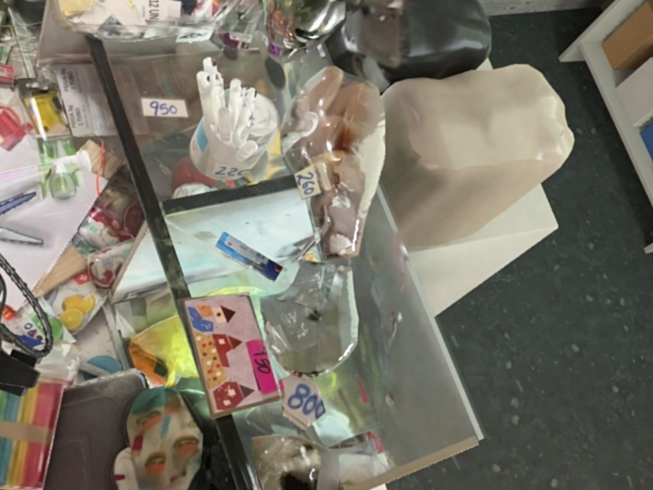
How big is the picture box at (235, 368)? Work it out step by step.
True size ~ 12.5 cm
Endpoints: (217, 294), (246, 409)
Size in the image = sqrt((246 - 217)**2 + (409 - 294)**2) = 119 px
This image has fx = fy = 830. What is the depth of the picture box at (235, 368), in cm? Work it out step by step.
Distance from the camera = focal length * true size / size in the image = 830 * 12.5 / 119 = 87.2 cm
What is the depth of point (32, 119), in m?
1.18
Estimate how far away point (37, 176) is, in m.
1.14
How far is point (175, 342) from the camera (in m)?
1.10
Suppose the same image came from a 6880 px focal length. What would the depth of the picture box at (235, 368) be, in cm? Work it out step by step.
Distance from the camera = focal length * true size / size in the image = 6880 * 12.5 / 119 = 722.7 cm
